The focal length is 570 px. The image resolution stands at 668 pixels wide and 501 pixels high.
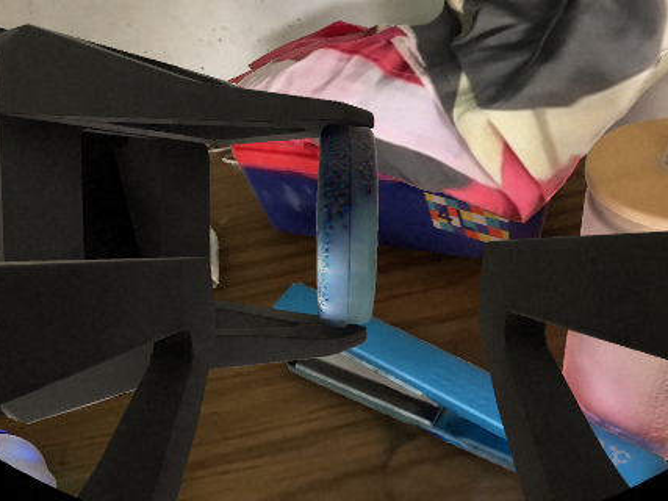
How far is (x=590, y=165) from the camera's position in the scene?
0.236m

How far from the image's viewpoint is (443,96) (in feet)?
1.219

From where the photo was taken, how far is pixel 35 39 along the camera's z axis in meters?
0.124

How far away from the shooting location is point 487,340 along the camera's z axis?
3.48 inches

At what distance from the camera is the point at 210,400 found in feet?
1.358

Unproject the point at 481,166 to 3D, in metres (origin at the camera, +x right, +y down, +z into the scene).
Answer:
(0.095, -0.054, 0.366)

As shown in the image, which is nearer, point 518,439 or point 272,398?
point 518,439

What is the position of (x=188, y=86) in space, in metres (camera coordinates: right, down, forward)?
(-0.030, -0.034, 0.117)

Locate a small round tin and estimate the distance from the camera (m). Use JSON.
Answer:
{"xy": [338, 163], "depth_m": 0.107}

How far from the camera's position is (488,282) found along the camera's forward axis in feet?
0.288

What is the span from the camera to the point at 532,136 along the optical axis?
346 mm

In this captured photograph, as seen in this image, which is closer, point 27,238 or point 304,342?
point 304,342

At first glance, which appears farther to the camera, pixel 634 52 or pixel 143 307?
pixel 634 52

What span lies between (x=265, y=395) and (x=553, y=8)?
333 mm

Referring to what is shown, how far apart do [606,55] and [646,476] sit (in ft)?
0.777

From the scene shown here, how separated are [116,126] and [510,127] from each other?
0.872ft

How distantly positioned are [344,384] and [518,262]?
0.327 meters

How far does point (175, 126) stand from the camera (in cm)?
15.2
